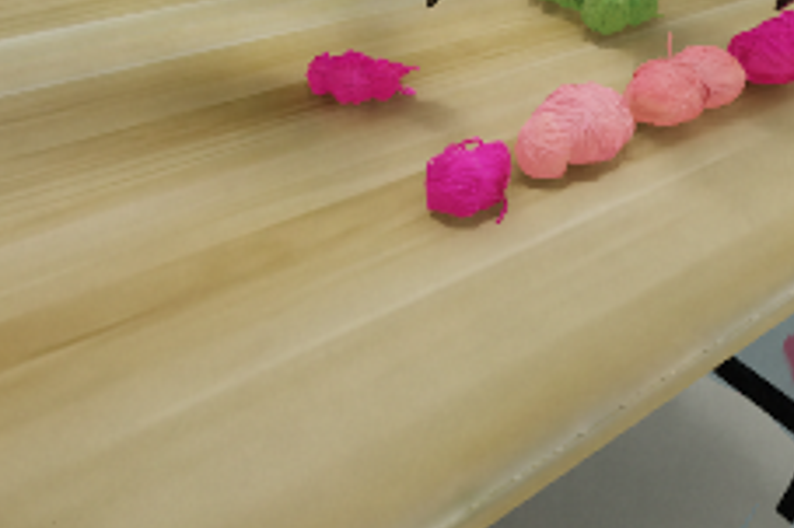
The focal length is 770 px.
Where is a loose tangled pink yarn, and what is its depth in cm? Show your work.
Pixel: (348, 85)
Opposite edges: (308, 66), (412, 94)
Apparent size = √((412 − 308)² + (94 − 66)²) = 108 px
Actual size ≈ 7.4 cm
Distance = focal length × actual size / apparent size = 770 × 7.4 / 108 = 52.8 cm
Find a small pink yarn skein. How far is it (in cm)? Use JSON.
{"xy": [480, 180], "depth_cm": 41.3}
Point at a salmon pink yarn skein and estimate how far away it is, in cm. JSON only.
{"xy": [578, 131], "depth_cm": 44.5}
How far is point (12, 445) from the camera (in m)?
0.296
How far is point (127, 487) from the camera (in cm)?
28.5
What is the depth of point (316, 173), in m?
0.460
